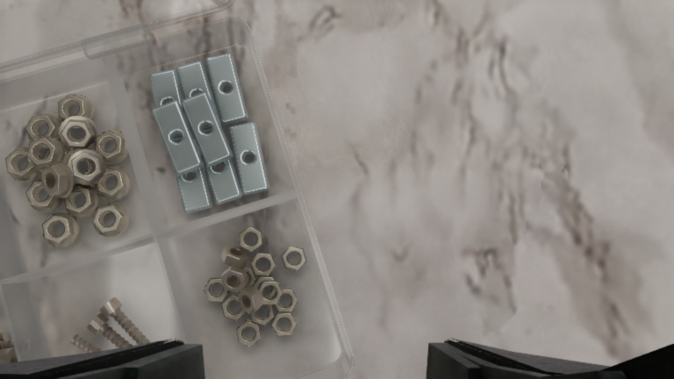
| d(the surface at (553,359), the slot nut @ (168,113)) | 6 inches |
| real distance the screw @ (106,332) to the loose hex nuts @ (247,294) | 2 inches |
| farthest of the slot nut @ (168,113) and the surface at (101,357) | The slot nut @ (168,113) |
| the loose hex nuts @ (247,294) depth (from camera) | 8 inches |
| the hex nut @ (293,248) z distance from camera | 8 inches |
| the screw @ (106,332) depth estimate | 8 inches |
